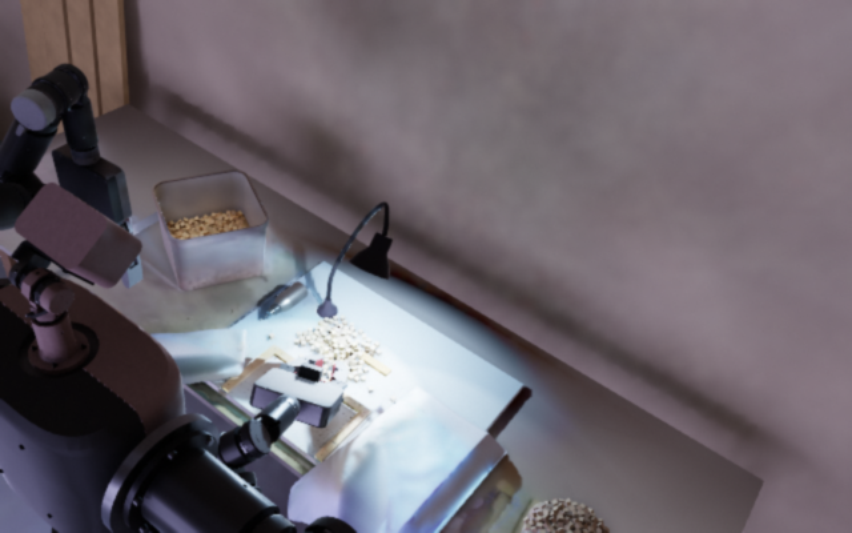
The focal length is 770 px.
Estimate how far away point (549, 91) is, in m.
1.622
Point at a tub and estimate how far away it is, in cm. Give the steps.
Pixel: (201, 217)
Opposite edges: (203, 174), (227, 283)
Apparent size = sqrt((227 - 203)^2 + (283 - 174)^2) = 112 px
True size ≈ 26.9 cm
Depth = focal length * true size / apparent size = 770 * 26.9 / 112 = 184.9 cm
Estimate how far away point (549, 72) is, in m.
1.600
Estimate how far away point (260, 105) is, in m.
2.199
